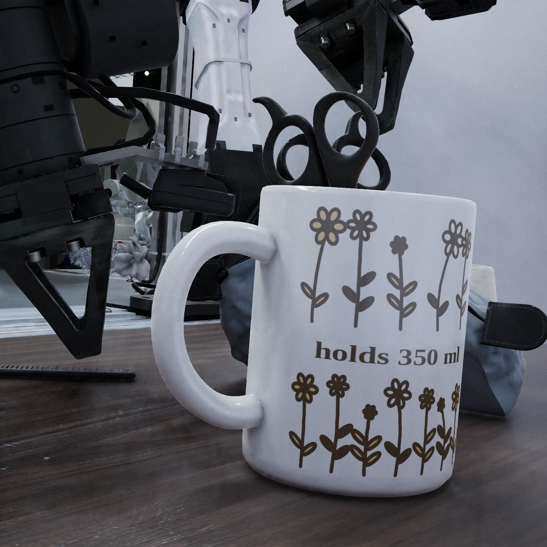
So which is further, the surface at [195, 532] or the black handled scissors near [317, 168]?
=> The black handled scissors near [317, 168].
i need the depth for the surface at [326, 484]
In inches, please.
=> 13.3 in.
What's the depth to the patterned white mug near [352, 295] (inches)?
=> 13.0 in.
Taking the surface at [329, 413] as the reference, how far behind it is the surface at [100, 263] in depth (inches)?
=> 6.5 in.
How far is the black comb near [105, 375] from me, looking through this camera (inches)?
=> 21.0 in.
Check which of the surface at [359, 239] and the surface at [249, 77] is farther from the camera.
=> The surface at [249, 77].
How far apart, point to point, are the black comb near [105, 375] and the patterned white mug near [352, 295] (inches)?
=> 9.6 in.
